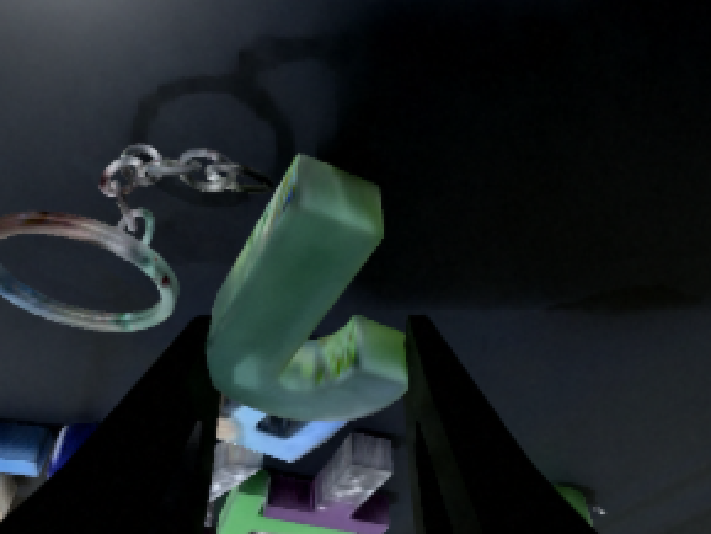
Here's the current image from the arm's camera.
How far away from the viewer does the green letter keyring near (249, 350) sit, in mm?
It's roughly 83 mm from the lens.
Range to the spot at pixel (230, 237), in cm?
I'd say 11.3 cm.
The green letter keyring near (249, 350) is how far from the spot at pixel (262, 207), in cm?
About 3.4 cm.
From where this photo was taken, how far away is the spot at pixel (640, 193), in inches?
It's about 4.2 in away.
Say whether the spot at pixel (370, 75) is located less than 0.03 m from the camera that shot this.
nope
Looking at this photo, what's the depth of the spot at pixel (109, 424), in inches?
2.5 in or so.
